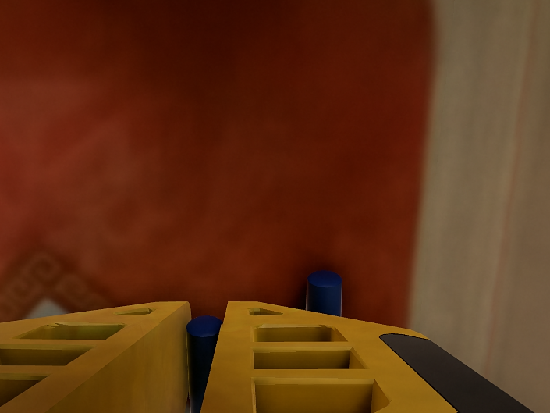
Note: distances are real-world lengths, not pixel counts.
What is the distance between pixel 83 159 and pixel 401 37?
0.059 meters

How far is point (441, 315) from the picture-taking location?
0.103m

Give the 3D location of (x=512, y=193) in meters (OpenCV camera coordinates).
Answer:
(0.041, -0.002, 0.090)

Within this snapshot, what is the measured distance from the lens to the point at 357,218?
0.096 m

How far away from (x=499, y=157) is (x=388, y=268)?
2.8cm

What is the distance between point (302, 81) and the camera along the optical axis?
0.088m

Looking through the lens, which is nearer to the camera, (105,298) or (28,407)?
(28,407)

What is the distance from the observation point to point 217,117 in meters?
0.090

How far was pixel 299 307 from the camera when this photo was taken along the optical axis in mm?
103

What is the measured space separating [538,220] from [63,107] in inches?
3.29

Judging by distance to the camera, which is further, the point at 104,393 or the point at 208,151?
the point at 208,151

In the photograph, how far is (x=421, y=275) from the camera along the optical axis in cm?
10.0

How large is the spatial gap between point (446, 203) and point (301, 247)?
2.8cm

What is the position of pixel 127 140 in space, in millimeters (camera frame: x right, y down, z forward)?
(-26, -12, 91)

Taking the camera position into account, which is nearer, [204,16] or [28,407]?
[28,407]

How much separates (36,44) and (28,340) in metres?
0.050

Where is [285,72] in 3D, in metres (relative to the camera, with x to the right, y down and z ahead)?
(0.002, -0.022, 0.087)

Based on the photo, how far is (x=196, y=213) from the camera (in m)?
0.096

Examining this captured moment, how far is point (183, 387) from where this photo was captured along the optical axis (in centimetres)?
8.9

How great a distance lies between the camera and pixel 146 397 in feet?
0.214

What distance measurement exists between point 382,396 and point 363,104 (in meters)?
0.057
